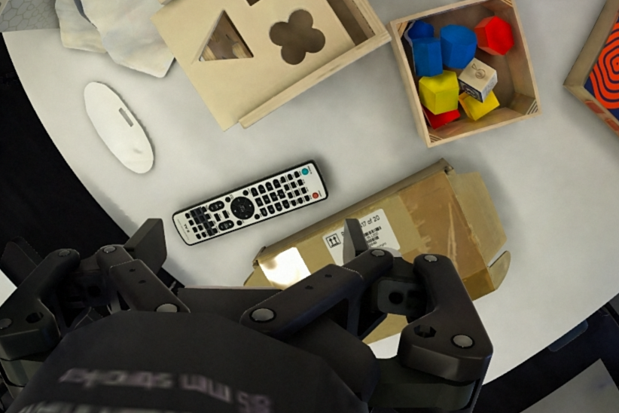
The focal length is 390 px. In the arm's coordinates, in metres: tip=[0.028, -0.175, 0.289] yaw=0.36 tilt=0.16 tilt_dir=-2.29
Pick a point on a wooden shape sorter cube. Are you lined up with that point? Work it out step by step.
Wooden shape sorter cube: at (315, 29)
Spot straight below the gripper: (313, 125)
Gap right in the picture: about 0.002 m
Gap up in the picture: about 0.109 m
Picture right, in the arm's axes = (cos(yaw), sin(yaw)) = (cos(0.36), sin(0.36)) = (0.936, 0.352)
Picture up, in the arm's axes = (-sin(yaw), cos(yaw)) = (-0.352, 0.936)
Move = gap right * picture right + gap up * picture up = 0.002 * (0.936, 0.352) + 0.109 * (-0.352, 0.936) = (-0.036, 0.103) m
Goal = tip + move = (0.028, -0.175) + (-0.036, 0.103) = (-0.008, -0.072) m
Length of the move = sqrt((-0.036)^2 + 0.103^2) = 0.109 m
Lined up (within 0.02 m)? 0.109 >= 0.02, so no
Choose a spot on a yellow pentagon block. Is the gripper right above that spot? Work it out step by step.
Yellow pentagon block: at (437, 94)
Spot straight below the gripper: (313, 125)
Gap right in the picture: about 0.127 m
Gap up in the picture: about 0.050 m
Picture right, in the arm's axes = (cos(yaw), sin(yaw)) = (cos(0.36), sin(0.36)) = (0.936, 0.352)
Picture up, in the arm's axes = (-sin(yaw), cos(yaw)) = (-0.352, 0.936)
Move = gap right * picture right + gap up * picture up = 0.127 * (0.936, 0.352) + 0.050 * (-0.352, 0.936) = (0.101, 0.092) m
Goal = tip + move = (0.028, -0.175) + (0.101, 0.092) = (0.129, -0.083) m
Length of the move = sqrt(0.101^2 + 0.092^2) = 0.137 m
Lined up (within 0.02 m)? 0.137 >= 0.02, so no
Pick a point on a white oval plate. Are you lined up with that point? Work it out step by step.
White oval plate: at (128, 139)
Spot straight below the gripper: (313, 125)
Gap right in the picture: about -0.246 m
Gap up in the picture: about -0.020 m
Picture right, in the arm's axes = (cos(yaw), sin(yaw)) = (cos(0.36), sin(0.36)) = (0.936, 0.352)
Picture up, in the arm's axes = (-sin(yaw), cos(yaw)) = (-0.352, 0.936)
Move = gap right * picture right + gap up * picture up = -0.246 * (0.936, 0.352) + (-0.020) * (-0.352, 0.936) = (-0.223, -0.105) m
Goal = tip + move = (0.028, -0.175) + (-0.223, -0.105) = (-0.195, -0.280) m
Length of the move = sqrt((-0.223)^2 + (-0.105)^2) = 0.246 m
Lined up (within 0.02 m)? 0.246 >= 0.02, so no
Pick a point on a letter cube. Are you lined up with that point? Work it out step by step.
Letter cube: at (478, 75)
Spot straight below the gripper: (313, 125)
Gap right in the picture: about 0.171 m
Gap up in the picture: about 0.071 m
Picture right, in the arm's axes = (cos(yaw), sin(yaw)) = (cos(0.36), sin(0.36)) = (0.936, 0.352)
Picture up, in the arm's axes = (-sin(yaw), cos(yaw)) = (-0.352, 0.936)
Move = gap right * picture right + gap up * picture up = 0.171 * (0.936, 0.352) + 0.071 * (-0.352, 0.936) = (0.135, 0.127) m
Goal = tip + move = (0.028, -0.175) + (0.135, 0.127) = (0.163, -0.048) m
Length of the move = sqrt(0.135^2 + 0.127^2) = 0.185 m
Lined up (within 0.02 m)? 0.185 >= 0.02, so no
